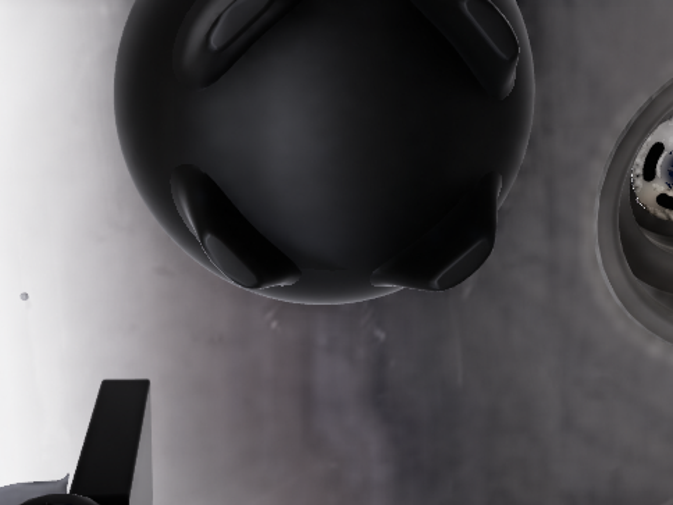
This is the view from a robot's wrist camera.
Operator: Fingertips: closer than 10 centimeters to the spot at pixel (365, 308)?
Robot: No
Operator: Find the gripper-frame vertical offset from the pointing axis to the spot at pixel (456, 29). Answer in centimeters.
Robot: 5.0 centimeters up
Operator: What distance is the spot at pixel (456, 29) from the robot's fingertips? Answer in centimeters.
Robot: About 11.7 centimeters
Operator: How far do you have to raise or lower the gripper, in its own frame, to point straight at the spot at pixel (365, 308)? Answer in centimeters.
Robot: 4.2 centimeters down
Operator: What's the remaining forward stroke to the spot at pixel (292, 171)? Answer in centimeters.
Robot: About 10.0 centimeters
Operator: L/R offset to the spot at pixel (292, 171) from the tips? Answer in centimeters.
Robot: 1.5 centimeters to the left
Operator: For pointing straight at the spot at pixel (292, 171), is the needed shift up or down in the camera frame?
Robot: Up
